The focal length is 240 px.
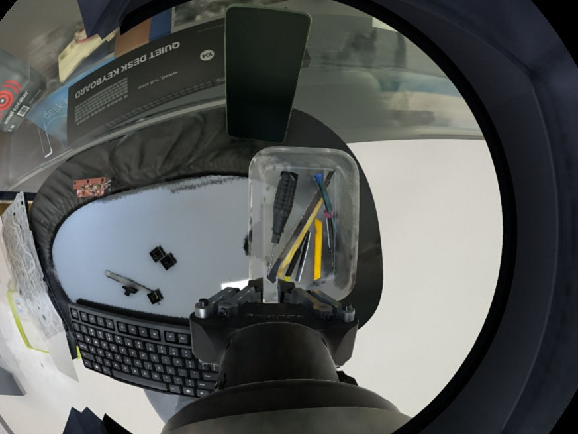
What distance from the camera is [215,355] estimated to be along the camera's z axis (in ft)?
0.315

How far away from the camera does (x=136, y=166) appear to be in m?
0.266

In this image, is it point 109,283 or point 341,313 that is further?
point 109,283

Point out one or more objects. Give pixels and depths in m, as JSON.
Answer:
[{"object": "yellow grey utility knife", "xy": [275, 269], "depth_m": 0.277}, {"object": "black screwdriver", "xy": [285, 196], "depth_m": 0.261}, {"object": "patterned membrane sheet", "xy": [28, 274], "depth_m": 0.229}, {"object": "phone", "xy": [259, 60], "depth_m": 0.182}]

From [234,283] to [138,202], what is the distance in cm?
16.9

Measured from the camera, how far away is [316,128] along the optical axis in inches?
11.38

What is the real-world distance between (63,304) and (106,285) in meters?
0.123

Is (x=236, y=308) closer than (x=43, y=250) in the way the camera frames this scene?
Yes

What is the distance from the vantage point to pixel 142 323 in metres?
0.258

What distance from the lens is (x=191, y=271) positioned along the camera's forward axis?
0.282 meters

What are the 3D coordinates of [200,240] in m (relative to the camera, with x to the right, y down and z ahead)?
(-0.111, 0.030, 0.282)

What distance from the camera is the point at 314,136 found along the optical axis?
11.38 inches

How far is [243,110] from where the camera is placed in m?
0.237

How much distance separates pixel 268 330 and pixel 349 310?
0.055 metres

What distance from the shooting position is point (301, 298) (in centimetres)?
14.2

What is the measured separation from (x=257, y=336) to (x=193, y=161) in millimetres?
250

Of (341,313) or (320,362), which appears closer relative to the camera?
(320,362)

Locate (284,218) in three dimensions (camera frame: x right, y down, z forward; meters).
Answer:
(-0.005, 0.001, 0.265)
